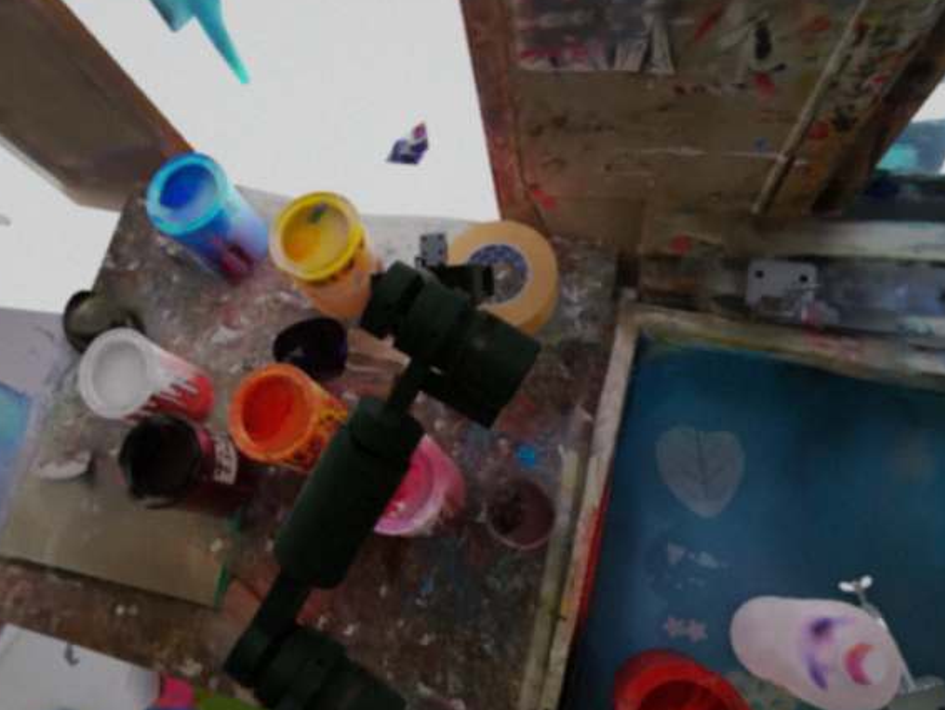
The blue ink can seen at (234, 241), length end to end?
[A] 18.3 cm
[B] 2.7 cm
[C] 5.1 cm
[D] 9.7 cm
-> [A]
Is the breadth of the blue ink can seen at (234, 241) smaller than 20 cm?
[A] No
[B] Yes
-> [B]
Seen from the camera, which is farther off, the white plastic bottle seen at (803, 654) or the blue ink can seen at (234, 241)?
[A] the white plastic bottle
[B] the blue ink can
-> [B]
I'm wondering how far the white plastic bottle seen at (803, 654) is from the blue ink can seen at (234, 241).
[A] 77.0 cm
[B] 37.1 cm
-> [A]
